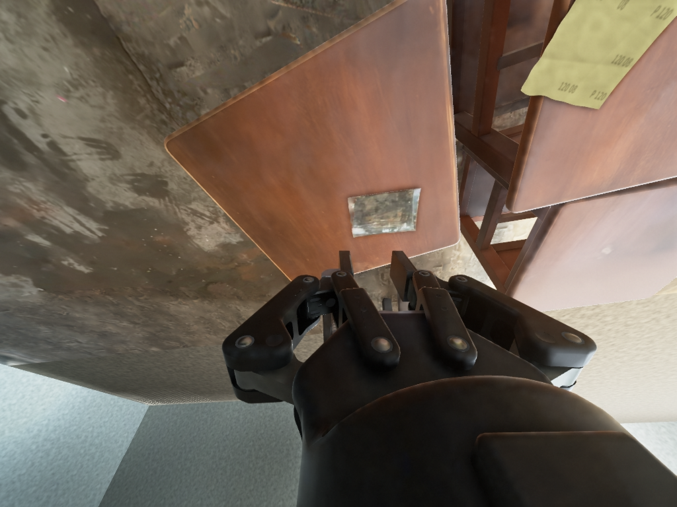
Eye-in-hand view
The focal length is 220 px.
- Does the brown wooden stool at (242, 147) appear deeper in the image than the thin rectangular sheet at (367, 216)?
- Nope.
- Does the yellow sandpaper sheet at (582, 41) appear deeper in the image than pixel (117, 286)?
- Nope.
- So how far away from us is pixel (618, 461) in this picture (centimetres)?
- 2.7 centimetres.
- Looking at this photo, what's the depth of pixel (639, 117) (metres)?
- 0.313 metres.
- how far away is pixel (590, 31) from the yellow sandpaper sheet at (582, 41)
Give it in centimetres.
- 0.9 centimetres.
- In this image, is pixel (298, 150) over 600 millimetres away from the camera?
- Nope.
